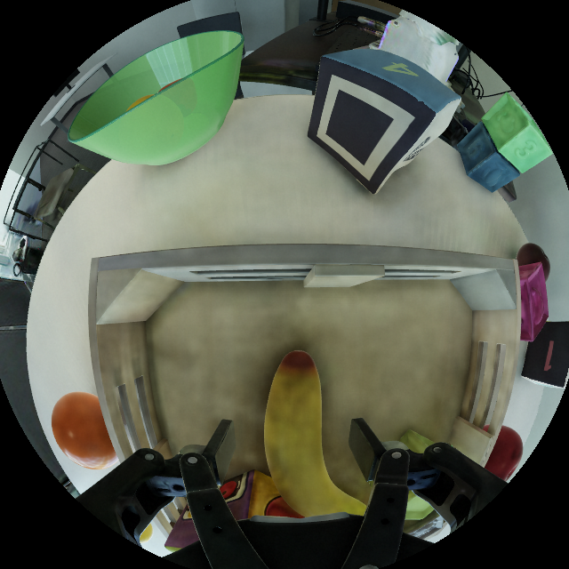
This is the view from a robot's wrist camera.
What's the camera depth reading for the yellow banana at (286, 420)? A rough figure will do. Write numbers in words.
Nine centimetres.
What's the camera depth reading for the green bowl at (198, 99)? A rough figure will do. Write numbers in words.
Eight centimetres.
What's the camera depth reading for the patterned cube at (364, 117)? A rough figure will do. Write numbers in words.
Nine centimetres.
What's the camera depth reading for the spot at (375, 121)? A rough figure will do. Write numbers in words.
Eight centimetres.
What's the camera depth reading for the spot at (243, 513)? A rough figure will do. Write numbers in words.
Seven centimetres.
